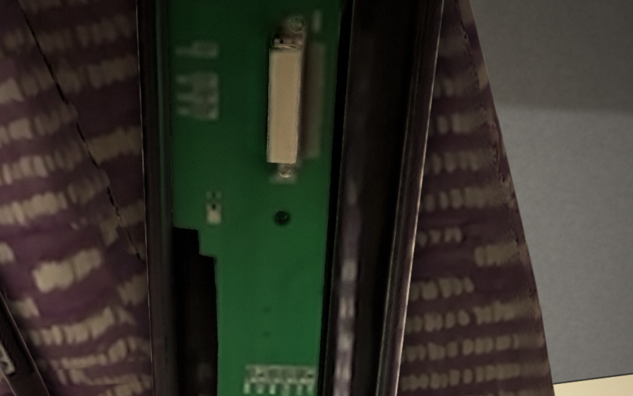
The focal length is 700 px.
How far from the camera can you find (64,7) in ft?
0.327

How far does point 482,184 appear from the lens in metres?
0.111

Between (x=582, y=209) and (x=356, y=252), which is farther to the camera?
(x=582, y=209)

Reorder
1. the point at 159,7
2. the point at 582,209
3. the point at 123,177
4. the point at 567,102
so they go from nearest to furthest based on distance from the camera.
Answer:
the point at 159,7
the point at 123,177
the point at 567,102
the point at 582,209

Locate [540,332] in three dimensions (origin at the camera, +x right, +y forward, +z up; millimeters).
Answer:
(39, 123, -23)

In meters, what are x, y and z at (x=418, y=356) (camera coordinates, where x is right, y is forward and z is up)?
(0.018, 0.124, -0.028)

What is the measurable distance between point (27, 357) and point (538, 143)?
462mm

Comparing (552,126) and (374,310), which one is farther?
(552,126)

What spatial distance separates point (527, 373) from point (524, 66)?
40.9cm

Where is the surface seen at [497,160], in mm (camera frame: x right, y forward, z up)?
(28, 109, 6)

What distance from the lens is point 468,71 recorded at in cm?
10.4

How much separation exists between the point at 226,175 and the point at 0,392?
0.067 m

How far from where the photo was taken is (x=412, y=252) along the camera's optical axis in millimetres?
97

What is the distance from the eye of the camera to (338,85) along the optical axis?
9.5 cm

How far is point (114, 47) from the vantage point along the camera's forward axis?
102 mm

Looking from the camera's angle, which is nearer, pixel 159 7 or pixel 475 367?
pixel 159 7

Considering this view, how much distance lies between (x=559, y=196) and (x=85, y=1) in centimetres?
49.1

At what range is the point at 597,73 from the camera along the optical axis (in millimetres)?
501

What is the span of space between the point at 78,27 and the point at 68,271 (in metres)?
0.041

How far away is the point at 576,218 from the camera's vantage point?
54.5cm

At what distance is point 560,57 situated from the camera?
0.497 m

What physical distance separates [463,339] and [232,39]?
0.220 feet

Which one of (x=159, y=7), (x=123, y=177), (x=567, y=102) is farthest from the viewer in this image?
(x=567, y=102)
